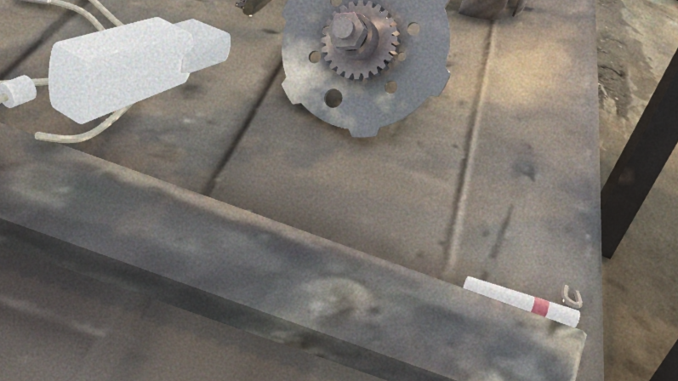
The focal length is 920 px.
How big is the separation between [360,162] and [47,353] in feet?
0.715

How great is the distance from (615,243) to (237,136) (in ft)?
3.513

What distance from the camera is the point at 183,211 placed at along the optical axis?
1.446 ft

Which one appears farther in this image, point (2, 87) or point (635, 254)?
point (635, 254)

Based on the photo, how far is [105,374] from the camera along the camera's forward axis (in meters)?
0.378

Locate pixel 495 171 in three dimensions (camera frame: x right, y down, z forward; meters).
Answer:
(0.094, -0.012, 0.556)

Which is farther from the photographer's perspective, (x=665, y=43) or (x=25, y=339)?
(x=665, y=43)

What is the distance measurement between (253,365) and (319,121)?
0.643 ft

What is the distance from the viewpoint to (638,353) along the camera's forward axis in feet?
4.383

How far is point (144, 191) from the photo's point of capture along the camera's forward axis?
44.5 cm

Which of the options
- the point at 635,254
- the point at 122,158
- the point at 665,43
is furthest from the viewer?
the point at 665,43

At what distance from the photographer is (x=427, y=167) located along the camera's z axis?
542 millimetres

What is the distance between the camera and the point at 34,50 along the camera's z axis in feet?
1.781

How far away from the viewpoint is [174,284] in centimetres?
40.6

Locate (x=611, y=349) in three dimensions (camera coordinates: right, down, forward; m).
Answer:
(0.390, 0.228, 1.323)

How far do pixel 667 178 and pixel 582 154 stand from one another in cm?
123.7

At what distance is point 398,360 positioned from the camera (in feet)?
1.315
